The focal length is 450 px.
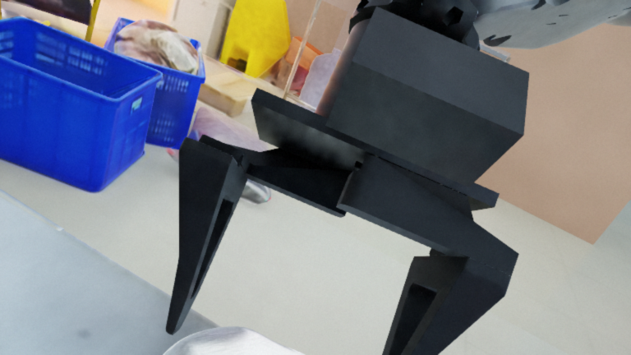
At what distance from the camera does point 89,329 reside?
21.8 centimetres

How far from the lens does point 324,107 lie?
192mm

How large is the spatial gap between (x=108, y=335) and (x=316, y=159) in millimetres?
134

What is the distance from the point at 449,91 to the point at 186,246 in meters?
0.115

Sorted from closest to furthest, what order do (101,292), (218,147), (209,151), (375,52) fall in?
(375,52) → (209,151) → (218,147) → (101,292)

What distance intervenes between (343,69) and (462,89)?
0.096m

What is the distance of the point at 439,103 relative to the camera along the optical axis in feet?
0.332

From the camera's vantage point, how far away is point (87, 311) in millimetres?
226

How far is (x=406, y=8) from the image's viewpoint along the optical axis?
0.601 feet

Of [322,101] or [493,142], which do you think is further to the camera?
[322,101]

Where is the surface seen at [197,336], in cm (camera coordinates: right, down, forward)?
(-5.2, 7.1, 19.9)

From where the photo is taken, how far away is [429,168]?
4.71 inches

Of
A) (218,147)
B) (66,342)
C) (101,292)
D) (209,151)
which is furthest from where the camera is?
(101,292)

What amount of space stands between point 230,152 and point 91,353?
11.7 centimetres

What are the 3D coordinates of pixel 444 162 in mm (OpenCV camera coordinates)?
(33, -4, 116)

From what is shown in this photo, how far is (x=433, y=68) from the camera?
0.105 m

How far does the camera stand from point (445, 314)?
0.562ft

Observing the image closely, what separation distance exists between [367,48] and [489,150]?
0.125ft

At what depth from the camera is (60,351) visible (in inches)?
8.00

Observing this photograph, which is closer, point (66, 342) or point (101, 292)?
point (66, 342)

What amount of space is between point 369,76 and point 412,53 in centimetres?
1.3

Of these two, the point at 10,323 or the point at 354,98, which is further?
the point at 10,323

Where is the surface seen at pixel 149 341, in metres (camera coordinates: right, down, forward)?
(-0.083, 0.082, 0.224)
